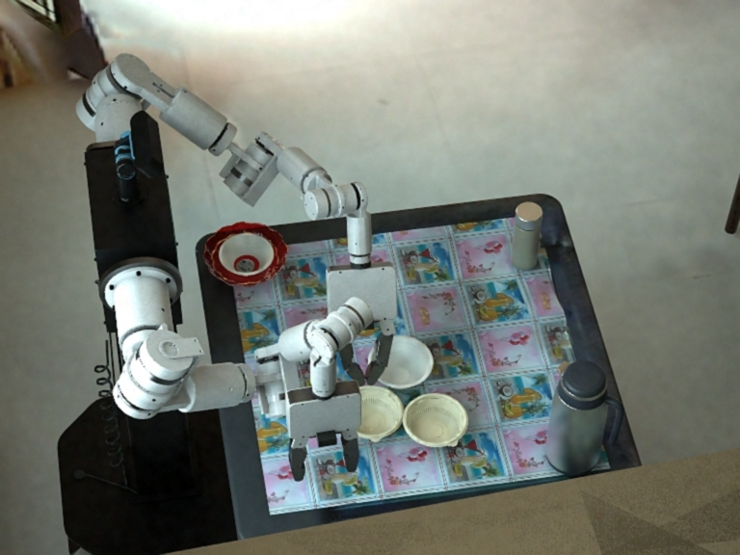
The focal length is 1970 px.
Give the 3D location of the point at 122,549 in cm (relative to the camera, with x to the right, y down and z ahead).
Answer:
(-60.7, 66.8, 483.0)

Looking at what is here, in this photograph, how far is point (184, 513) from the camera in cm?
489.9

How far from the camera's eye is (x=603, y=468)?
14.689 feet

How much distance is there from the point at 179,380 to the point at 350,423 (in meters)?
0.417

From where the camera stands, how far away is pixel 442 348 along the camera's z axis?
468.9 cm

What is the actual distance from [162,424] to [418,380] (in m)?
0.625

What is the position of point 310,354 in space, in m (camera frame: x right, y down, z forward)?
(-0.120, 0.156, 3.996)

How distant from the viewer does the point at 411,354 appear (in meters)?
4.649

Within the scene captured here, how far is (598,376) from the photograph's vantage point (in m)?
4.263

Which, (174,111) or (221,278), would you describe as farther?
(221,278)

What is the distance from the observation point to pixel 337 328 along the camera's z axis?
3.947m

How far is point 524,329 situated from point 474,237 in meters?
0.308

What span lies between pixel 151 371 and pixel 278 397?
39.1 centimetres

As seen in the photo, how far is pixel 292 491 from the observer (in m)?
4.427

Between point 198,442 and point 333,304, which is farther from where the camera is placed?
point 198,442

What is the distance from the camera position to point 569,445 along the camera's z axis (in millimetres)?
4369

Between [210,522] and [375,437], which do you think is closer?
[375,437]
